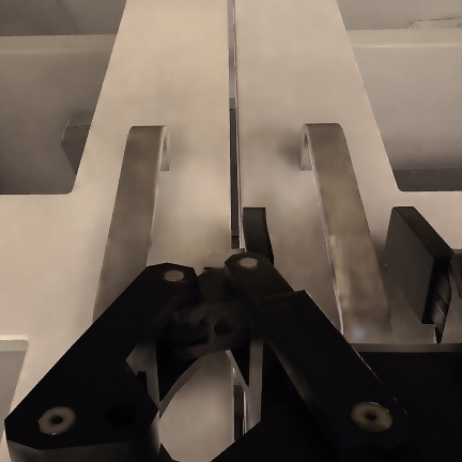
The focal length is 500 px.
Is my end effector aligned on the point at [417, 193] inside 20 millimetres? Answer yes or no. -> no
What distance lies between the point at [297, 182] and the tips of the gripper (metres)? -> 0.037 metres
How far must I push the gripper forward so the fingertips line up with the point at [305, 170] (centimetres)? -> 4.2 centimetres
